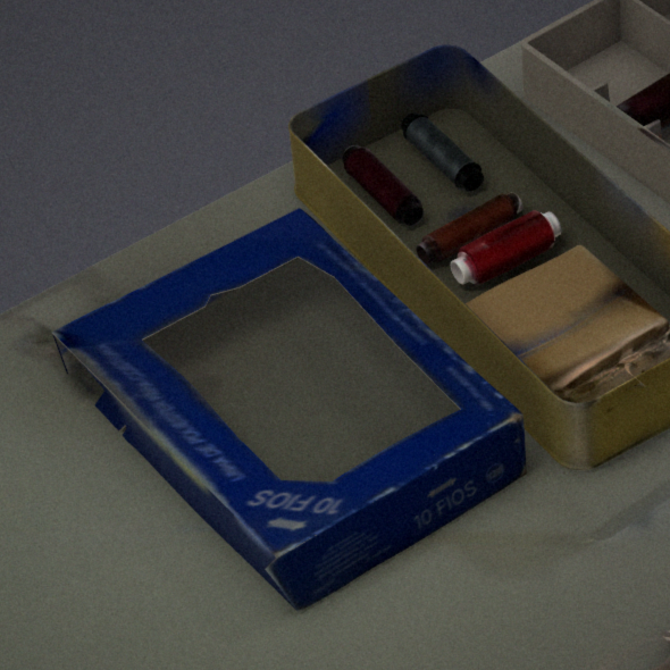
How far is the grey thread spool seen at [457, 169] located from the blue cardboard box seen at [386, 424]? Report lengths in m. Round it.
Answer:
0.2
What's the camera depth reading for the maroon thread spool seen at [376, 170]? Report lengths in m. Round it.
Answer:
1.6
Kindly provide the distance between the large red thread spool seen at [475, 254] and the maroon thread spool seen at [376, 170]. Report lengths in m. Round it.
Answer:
0.1
